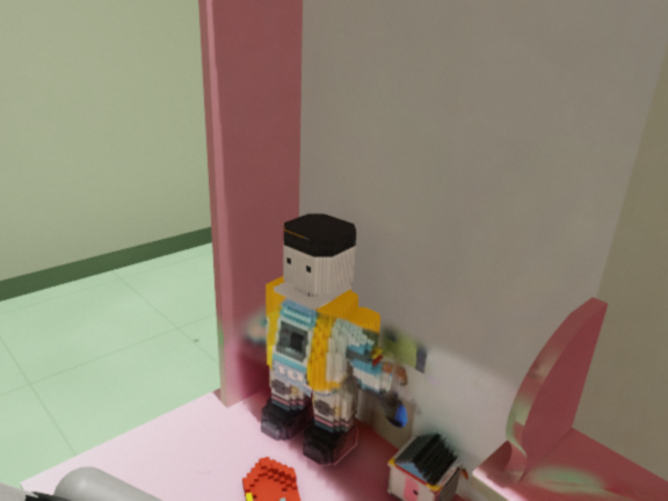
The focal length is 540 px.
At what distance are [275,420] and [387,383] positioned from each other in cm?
20.8

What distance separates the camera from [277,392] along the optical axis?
0.83 meters

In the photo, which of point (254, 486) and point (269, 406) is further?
point (269, 406)

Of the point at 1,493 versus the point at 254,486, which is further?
the point at 254,486

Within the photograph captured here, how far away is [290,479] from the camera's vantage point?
74.7 cm

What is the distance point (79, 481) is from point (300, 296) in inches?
15.35

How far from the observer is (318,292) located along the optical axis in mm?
695

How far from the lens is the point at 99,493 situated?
13.94 inches

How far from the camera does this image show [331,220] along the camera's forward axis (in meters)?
0.73

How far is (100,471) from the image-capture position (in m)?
0.37

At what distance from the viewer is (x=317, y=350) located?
28.04 inches

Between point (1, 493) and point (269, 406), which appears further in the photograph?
point (269, 406)

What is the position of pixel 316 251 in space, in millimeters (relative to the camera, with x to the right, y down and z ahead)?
(-22, 2, 670)

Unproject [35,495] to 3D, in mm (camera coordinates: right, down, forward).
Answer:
(-184, 152, 337)

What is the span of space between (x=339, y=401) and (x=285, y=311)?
0.15 meters

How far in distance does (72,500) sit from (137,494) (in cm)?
3.9

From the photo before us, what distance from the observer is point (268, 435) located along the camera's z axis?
83.8 cm

